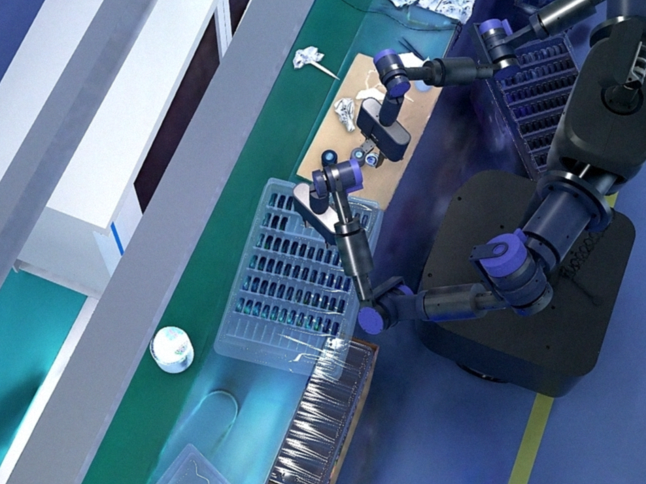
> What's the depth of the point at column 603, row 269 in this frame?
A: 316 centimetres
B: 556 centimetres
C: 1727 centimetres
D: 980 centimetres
A
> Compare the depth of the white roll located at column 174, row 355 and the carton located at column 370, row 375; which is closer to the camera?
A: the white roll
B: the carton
A
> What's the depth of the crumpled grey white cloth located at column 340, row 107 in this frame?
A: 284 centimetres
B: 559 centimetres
A
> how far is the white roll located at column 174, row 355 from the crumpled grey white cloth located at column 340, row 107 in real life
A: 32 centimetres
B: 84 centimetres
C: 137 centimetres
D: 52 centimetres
B
